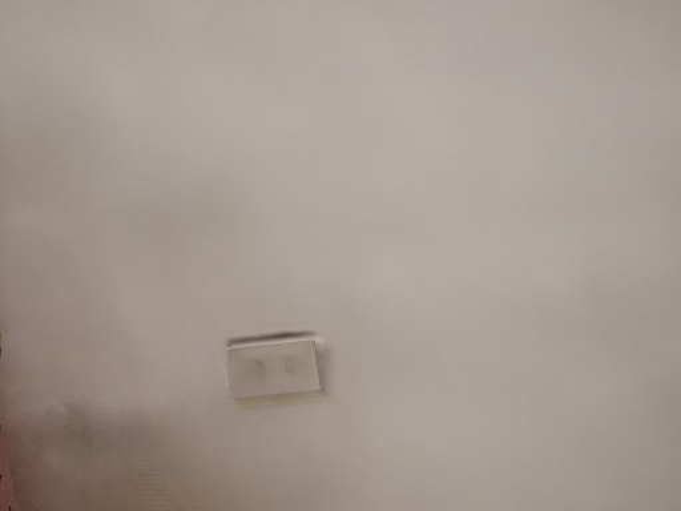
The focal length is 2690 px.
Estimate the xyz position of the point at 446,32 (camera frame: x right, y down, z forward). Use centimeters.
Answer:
(12.8, -26.9, 325.4)

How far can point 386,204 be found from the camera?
3336 mm

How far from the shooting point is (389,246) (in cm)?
335.7

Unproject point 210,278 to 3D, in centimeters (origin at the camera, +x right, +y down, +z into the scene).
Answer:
(-16.3, 2.9, 337.4)

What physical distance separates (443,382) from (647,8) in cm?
54.8

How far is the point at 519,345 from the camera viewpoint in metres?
3.40

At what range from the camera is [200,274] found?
132.77 inches

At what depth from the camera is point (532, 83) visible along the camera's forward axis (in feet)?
10.75

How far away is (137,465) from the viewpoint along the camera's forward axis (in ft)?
11.37

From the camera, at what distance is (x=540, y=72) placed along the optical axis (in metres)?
3.27

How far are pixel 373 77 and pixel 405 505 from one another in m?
0.58

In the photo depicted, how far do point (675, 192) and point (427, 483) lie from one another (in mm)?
500

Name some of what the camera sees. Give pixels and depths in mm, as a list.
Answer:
- white wall socket (278, 361): 3406 mm

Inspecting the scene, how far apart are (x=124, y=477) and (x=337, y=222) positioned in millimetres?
445

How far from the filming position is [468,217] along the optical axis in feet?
10.96
